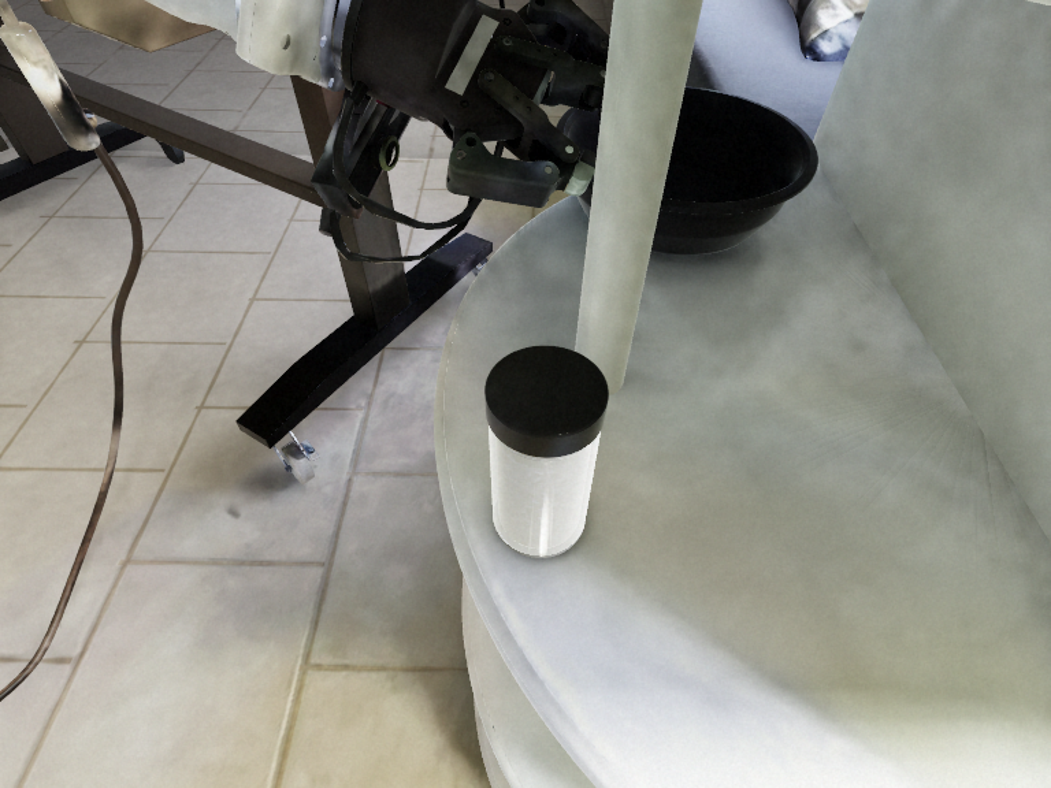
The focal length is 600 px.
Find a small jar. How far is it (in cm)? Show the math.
Location: (533, 490)
Edges: (491, 490), (589, 496)
Apparent span = sqrt((589 - 491)^2 + (496 - 490)^2) = 98 px
True span: about 4.0 cm
Distance from the camera = focal length * true span / apparent span = 600 * 4.0 / 98 = 24.5 cm
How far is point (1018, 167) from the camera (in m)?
0.300
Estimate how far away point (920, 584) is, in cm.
26.1
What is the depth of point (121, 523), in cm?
94.5
